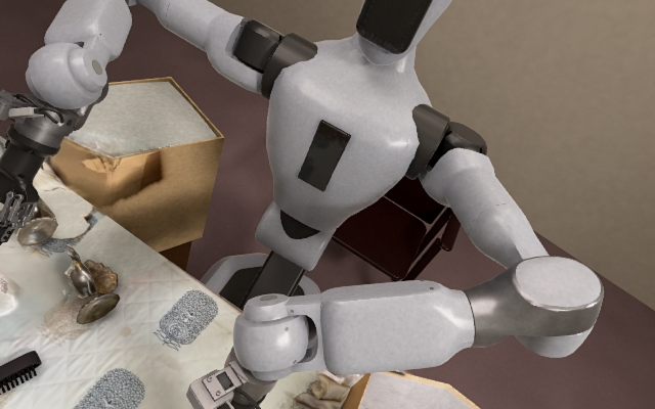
need distance point (x=161, y=96) to the black cleaning brush @ (x=23, y=365)
(A) 1.503m (B) 0.326m (C) 0.700m (D) 3.229m
=> C
need distance point (x=163, y=104) to point (x=60, y=175)
(A) 0.195m (B) 0.688m (C) 0.452m (D) 0.297m
=> D
need distance point (x=373, y=18) to point (x=169, y=154)
(A) 1.260m (B) 0.624m (C) 0.309m
=> B
need distance point (x=186, y=171) to point (x=480, y=237)
(A) 3.424m (B) 1.633m (C) 0.779m
=> C
Which is closer to the camera if you compare point (x=169, y=154) and the black cleaning brush @ (x=23, y=365)?
(A) point (x=169, y=154) (B) the black cleaning brush @ (x=23, y=365)
=> B
Tell me the distance between the camera and point (x=161, y=96).
(A) 0.740m (B) 1.128m
=> B
